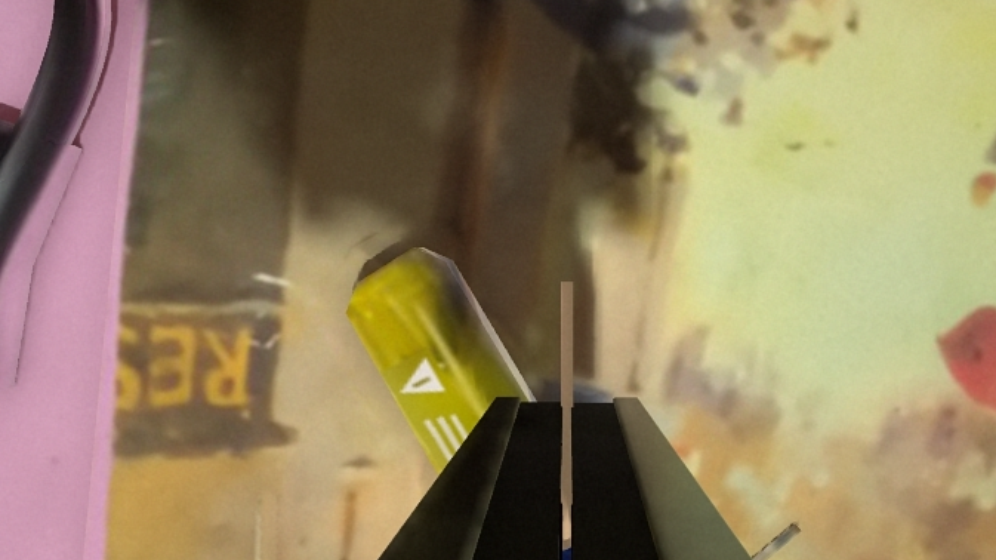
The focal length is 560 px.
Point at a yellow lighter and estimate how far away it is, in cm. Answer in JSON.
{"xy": [441, 354], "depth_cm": 12.4}
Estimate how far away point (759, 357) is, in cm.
13.2
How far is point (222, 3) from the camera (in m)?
0.121
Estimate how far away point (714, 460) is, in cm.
13.5
